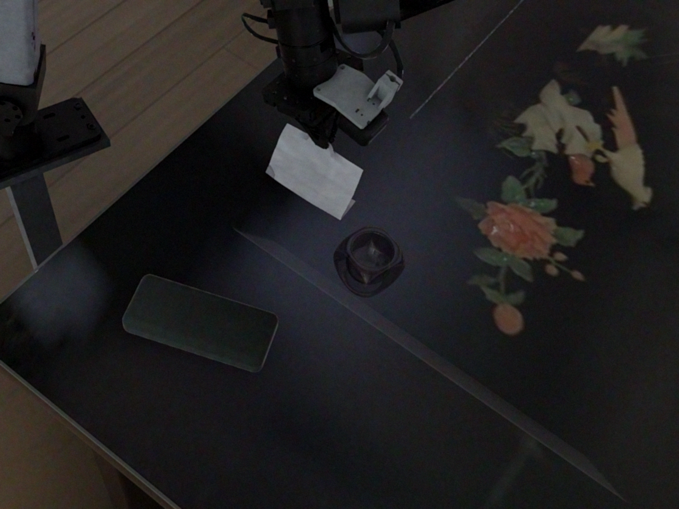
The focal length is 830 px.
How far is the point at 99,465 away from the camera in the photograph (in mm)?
1228

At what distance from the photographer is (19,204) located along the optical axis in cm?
104.4

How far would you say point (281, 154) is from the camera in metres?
1.01

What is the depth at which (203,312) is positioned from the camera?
881mm

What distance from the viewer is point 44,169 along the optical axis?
99.3 centimetres

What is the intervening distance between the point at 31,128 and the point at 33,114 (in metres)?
0.06

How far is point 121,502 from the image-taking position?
1.34m

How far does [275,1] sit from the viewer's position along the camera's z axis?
30.33 inches

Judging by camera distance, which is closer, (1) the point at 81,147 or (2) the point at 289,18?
(2) the point at 289,18

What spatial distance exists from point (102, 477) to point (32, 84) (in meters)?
0.67

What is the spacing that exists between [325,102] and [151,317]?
28.9cm

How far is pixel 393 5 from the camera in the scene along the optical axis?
79.6 cm

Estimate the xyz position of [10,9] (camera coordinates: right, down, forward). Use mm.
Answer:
(-312, -232, 787)

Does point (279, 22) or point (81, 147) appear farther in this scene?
point (81, 147)

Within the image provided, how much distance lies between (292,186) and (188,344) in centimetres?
24.9

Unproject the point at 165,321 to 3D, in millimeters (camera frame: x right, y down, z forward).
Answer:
(-183, 70, 870)

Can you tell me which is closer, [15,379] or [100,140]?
[15,379]
